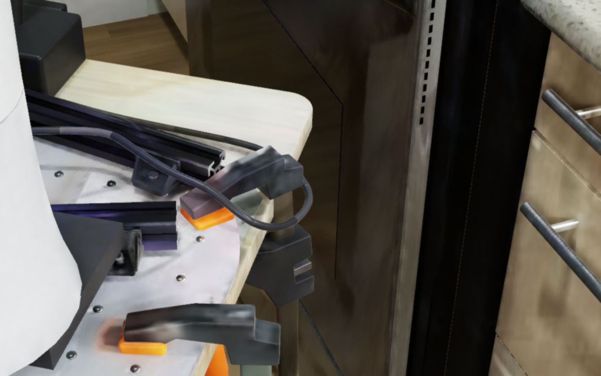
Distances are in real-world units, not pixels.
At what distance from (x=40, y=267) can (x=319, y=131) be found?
65.7 centimetres

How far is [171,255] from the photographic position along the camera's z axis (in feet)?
2.281

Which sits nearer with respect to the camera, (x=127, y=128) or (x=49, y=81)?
(x=127, y=128)

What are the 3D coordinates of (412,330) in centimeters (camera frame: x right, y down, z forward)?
(12.1, 15.3, 114.5)

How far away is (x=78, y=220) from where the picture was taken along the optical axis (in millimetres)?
673

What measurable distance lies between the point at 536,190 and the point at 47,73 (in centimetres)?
48.2

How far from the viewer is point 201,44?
162.8 cm

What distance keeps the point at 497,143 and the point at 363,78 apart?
14.5 cm

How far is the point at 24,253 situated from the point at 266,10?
775mm

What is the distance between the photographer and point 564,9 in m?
0.865

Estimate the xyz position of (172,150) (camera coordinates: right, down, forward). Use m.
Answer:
(-0.090, -0.026, 0.743)

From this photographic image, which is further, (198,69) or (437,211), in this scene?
(198,69)

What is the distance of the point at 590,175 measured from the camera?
0.944 m

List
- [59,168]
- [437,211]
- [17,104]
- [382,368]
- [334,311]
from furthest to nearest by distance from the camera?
[334,311]
[382,368]
[437,211]
[59,168]
[17,104]

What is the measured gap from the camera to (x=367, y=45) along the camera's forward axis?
101.8 cm

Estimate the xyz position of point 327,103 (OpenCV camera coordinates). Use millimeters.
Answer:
(29, -92, 1155)

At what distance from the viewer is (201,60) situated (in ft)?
5.426

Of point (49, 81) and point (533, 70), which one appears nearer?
point (49, 81)

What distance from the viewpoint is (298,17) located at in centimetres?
118.6

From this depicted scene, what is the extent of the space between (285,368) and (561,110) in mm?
318

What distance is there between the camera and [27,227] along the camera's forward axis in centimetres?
55.5

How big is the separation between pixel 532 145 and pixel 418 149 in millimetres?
121

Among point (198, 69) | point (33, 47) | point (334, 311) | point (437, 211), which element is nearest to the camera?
point (33, 47)
